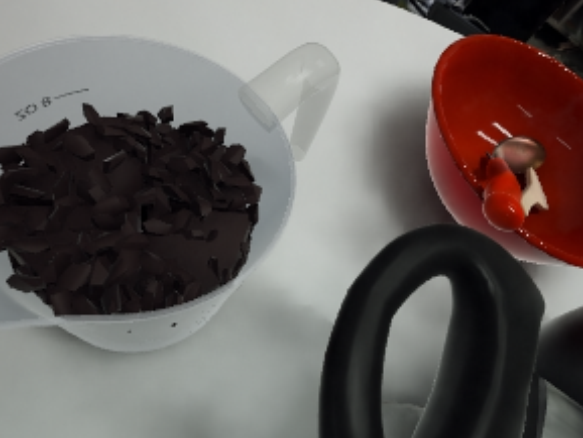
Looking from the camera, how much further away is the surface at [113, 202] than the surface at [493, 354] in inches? 1.8 inches
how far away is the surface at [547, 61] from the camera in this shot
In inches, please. 9.6 inches
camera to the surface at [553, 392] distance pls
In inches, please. 3.3 inches
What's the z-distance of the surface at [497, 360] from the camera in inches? 2.9 inches
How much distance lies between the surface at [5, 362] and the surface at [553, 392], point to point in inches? 7.0 inches
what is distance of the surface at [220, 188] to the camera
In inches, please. 5.4 inches
